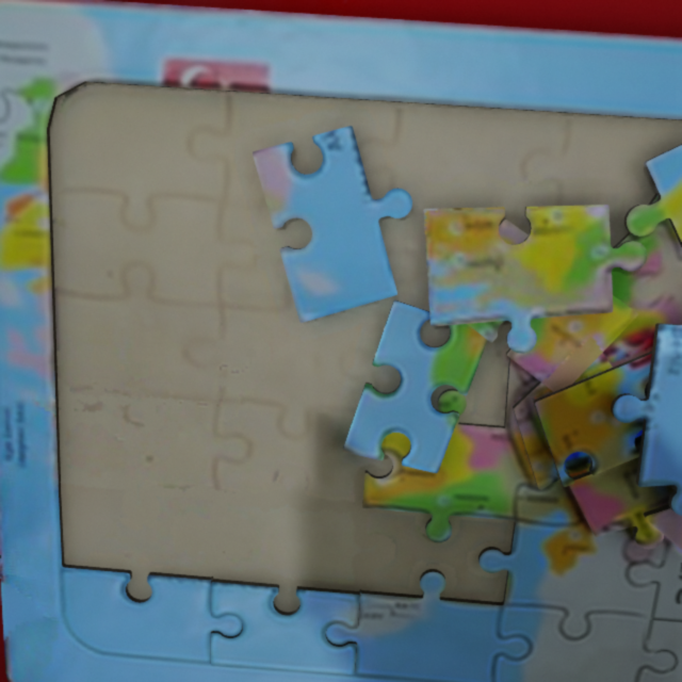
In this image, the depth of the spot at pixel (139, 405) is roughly 21 centimeters.
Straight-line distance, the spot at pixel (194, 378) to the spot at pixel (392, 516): 8 centimeters.
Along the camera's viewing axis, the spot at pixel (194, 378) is 21 centimeters out.
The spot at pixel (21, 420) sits 21 centimeters from the camera.
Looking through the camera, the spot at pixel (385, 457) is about 21 centimeters away.
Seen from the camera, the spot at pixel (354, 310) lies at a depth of 20 centimeters.
